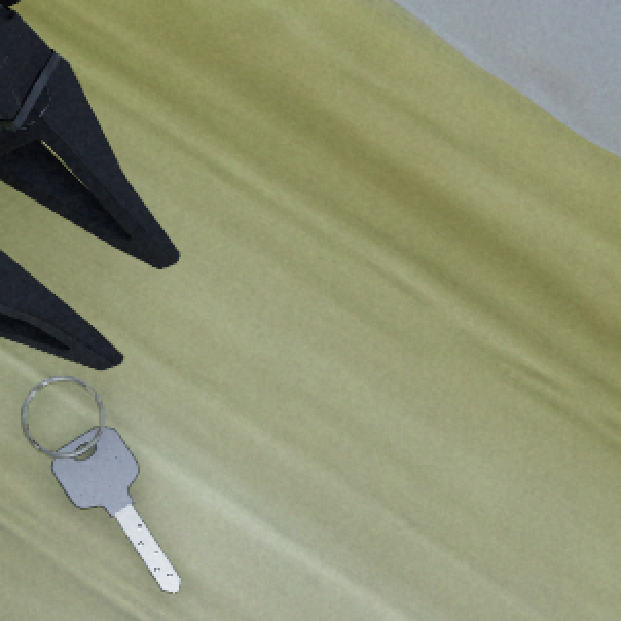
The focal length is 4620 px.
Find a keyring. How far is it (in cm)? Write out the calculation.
Position in the image: (110, 473)
Endpoints: (80, 507), (139, 465)
Apparent size = √((139 − 80)² + (507 − 465)²) = 72 px
Actual size ≈ 2.4 cm
Depth = focal length × actual size ÷ apparent size = 4620 × 2.4 ÷ 72 = 154.0 cm
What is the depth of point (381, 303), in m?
1.553
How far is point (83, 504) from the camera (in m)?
1.535
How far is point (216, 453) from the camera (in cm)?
154.2
